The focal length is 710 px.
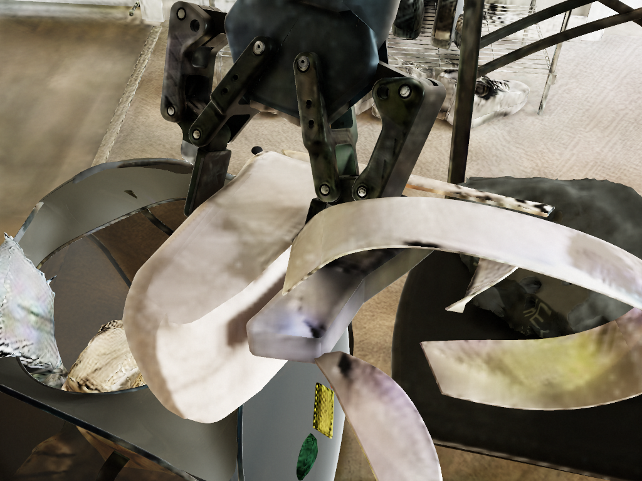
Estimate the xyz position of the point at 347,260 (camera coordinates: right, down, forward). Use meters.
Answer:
(0.013, 0.010, 0.339)

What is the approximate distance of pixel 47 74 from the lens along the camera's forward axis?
2.095 metres

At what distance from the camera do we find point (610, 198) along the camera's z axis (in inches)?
33.44

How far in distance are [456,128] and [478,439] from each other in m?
0.446

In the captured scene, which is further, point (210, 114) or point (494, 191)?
point (494, 191)

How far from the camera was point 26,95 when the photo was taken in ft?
6.611

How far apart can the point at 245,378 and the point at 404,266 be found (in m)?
0.099

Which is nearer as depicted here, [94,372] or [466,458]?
[94,372]

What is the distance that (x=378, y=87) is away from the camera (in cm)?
30.3

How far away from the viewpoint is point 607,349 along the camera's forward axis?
0.326m

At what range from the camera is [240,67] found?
331 mm

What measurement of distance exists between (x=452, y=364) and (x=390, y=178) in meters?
0.095

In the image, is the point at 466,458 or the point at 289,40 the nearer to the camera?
the point at 289,40

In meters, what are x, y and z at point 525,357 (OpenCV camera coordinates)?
(0.098, 0.056, 0.341)

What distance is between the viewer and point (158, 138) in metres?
1.881

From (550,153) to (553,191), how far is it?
106.8 cm

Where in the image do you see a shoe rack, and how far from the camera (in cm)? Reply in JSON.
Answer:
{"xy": [553, 64], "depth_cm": 186.7}

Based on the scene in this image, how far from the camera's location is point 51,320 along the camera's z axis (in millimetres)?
779
